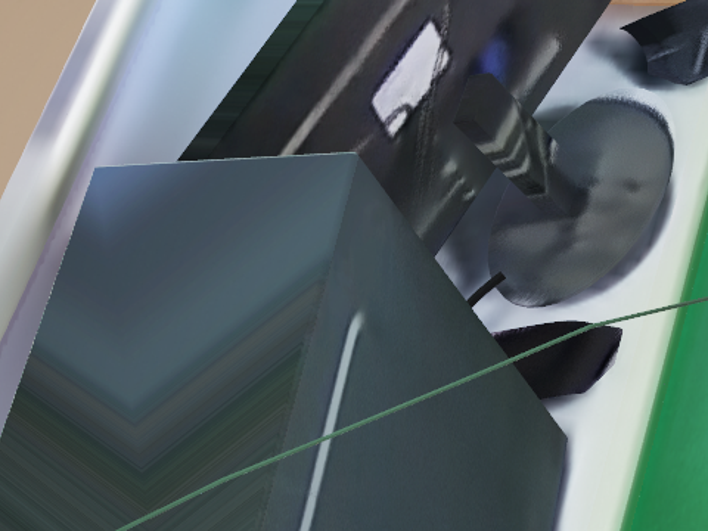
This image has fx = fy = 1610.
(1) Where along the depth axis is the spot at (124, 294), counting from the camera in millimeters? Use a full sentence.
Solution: From the viewpoint of this photo, the spot at (124, 294) is 926 mm away.
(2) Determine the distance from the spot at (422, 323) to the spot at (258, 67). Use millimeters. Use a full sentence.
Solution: In the real scene, the spot at (422, 323) and the spot at (258, 67) are separated by 223 mm, point to point.
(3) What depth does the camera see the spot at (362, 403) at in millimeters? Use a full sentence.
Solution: Measured from the camera, the spot at (362, 403) is 907 mm away.
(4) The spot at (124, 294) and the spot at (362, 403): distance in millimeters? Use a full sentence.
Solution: The estimated distance from the spot at (362, 403) to the spot at (124, 294) is 151 mm.
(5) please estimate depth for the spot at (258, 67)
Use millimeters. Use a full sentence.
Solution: The distance between the camera and the spot at (258, 67) comes out to 1080 mm.
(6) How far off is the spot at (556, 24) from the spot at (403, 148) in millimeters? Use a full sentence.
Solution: The spot at (556, 24) lies at a distance from the spot at (403, 148) of about 188 mm.
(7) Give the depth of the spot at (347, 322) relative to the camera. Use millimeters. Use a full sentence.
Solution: The image puts the spot at (347, 322) at a depth of 893 mm.
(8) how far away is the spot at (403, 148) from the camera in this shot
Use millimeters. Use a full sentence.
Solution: Looking through the camera, the spot at (403, 148) is about 1205 mm away.
